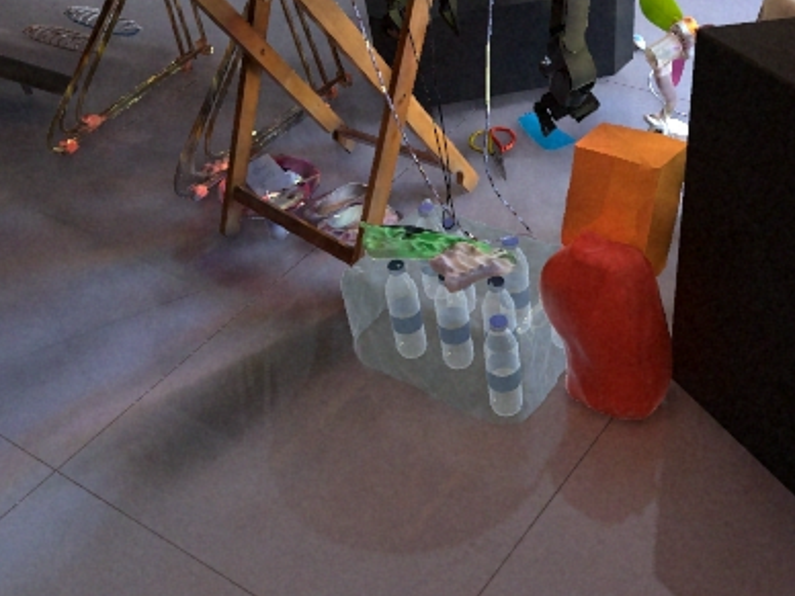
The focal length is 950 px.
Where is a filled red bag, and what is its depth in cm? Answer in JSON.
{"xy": [617, 242], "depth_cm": 138.5}
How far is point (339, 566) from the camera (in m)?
1.429
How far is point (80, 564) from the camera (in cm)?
147.5
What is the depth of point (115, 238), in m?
2.043
